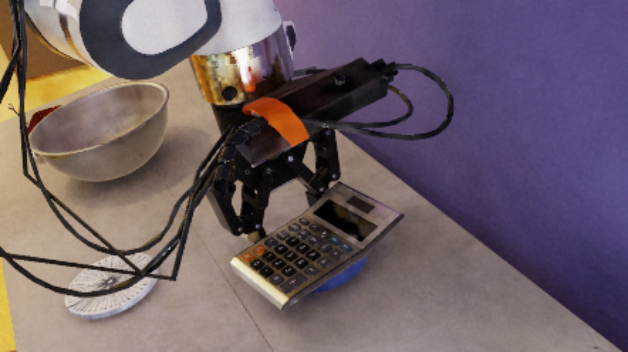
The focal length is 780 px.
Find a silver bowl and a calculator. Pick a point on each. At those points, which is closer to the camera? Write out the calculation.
Silver bowl: pixel (90, 154), depth ≈ 97.0 cm
Calculator: pixel (301, 249), depth ≈ 72.8 cm
Comparison: 72.8 < 97.0
Closer to the camera: calculator
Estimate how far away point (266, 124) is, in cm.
61.5
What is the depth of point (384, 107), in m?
0.868
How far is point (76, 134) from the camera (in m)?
1.114
